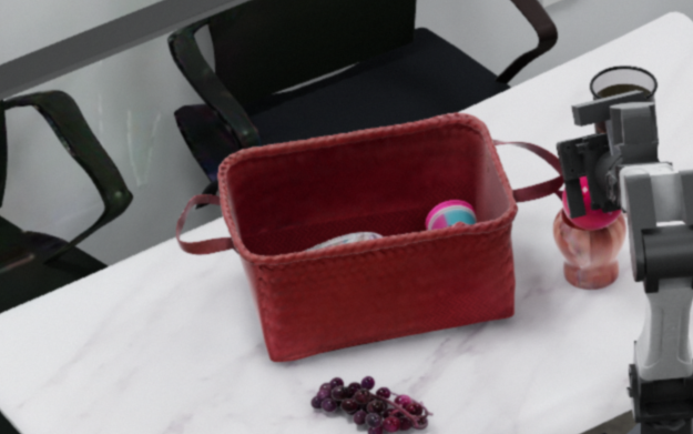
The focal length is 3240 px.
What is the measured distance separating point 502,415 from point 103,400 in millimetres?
521

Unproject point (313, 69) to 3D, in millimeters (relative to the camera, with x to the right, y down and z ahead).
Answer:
(-54, -238, 5229)

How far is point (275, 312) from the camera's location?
4.19 meters

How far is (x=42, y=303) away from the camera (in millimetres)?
4382

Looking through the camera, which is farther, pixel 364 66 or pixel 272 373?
pixel 364 66

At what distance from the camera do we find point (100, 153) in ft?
15.68

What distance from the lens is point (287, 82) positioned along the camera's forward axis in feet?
17.11

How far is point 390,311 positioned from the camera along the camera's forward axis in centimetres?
422.6

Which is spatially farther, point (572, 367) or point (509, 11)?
point (509, 11)

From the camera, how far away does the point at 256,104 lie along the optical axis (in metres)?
5.25

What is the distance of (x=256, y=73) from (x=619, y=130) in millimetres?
1203

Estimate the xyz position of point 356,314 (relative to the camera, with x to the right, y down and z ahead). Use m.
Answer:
(0.013, 0.127, 4.218)

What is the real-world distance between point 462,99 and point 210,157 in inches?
16.57

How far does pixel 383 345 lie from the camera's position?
167.62 inches

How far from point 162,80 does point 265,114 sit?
7.46 inches

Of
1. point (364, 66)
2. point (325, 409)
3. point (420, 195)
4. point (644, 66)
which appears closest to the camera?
point (325, 409)

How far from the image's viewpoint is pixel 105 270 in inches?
174.50
